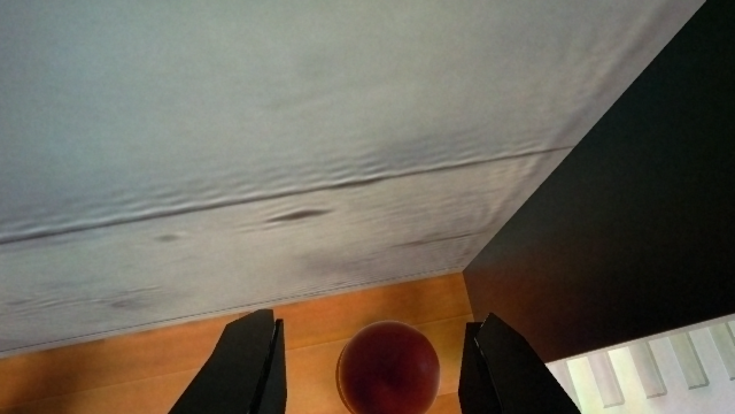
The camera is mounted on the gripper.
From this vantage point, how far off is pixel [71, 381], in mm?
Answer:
192 millimeters
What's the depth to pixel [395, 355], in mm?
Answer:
130 millimeters
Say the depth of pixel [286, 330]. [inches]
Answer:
7.9 inches
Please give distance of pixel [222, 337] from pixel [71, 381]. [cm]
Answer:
14.1 centimeters
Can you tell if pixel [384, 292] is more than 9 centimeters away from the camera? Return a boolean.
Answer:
true
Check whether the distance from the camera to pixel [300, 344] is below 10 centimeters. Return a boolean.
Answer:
false
